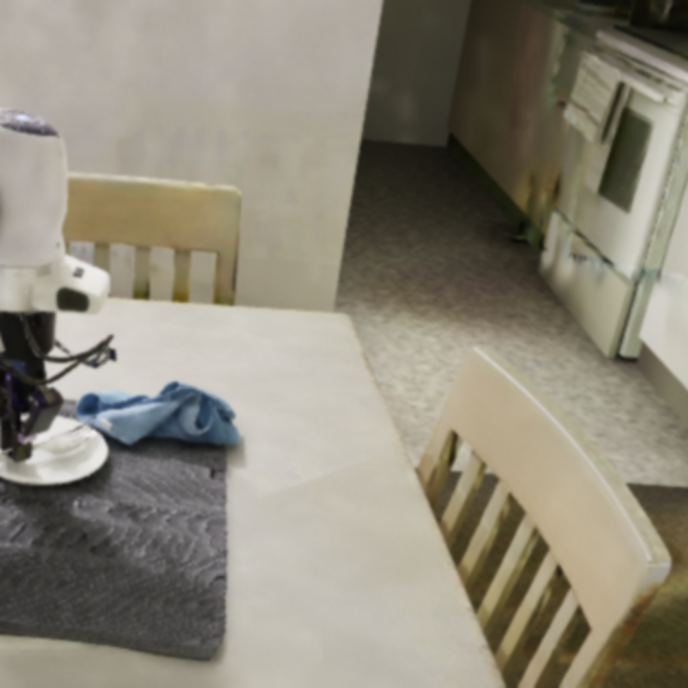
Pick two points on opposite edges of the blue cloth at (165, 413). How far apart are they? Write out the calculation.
True size ≈ 18.3 cm
Edge pixels: (75, 413), (235, 413)
Size in pixels = 235 - 75 = 160 px
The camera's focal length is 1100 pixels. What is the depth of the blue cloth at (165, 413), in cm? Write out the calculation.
Depth = focal length × true size / size in pixels = 1100 × 18.3 / 160 = 125.8 cm
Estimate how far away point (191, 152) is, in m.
2.354
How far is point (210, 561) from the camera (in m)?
1.041
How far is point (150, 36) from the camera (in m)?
2.249
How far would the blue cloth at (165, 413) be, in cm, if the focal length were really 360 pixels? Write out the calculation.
Depth = focal length × true size / size in pixels = 360 × 18.3 / 160 = 41.2 cm
